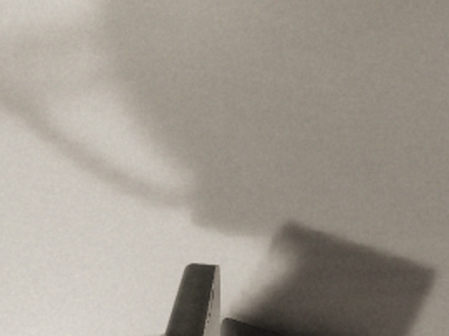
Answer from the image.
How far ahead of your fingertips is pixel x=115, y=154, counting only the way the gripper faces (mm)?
82 mm

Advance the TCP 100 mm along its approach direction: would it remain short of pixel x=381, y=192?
No

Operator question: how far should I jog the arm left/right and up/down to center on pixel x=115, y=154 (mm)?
Left by 83 mm, then up by 6 mm

